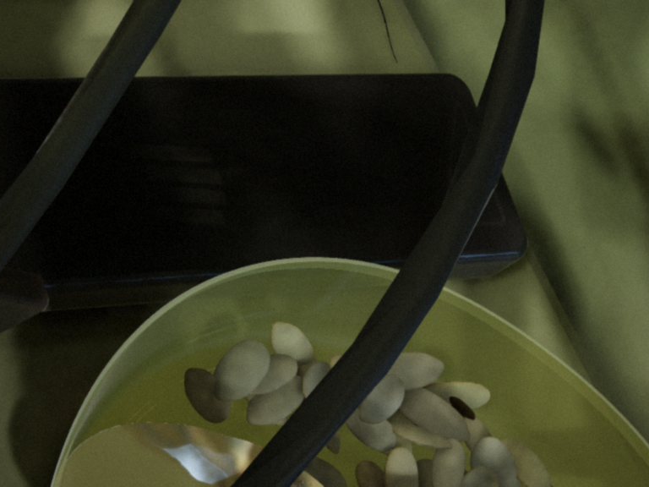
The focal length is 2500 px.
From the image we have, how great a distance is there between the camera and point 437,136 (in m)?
0.626

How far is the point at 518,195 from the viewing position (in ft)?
2.167

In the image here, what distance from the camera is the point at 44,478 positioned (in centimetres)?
54.1

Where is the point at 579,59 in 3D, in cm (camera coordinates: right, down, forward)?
(6.5, -4.7, 63.4)

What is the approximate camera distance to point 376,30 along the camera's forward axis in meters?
0.656

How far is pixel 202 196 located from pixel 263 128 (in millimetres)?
29

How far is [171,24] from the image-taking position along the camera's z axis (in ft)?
2.025

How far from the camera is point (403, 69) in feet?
2.152

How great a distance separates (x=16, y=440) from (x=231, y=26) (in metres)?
0.137

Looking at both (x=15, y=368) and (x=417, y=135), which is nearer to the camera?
(x=15, y=368)

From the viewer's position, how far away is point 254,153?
590 millimetres

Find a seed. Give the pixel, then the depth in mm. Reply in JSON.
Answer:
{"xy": [418, 435], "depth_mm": 589}

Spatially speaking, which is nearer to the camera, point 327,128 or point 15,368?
point 15,368

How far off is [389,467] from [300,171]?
0.241 ft

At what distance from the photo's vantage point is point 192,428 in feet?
1.814

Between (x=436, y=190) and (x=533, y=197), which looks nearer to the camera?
(x=436, y=190)

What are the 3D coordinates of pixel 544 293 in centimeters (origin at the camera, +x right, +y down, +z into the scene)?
(5.7, 1.3, 65.0)

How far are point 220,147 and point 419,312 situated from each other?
0.339m
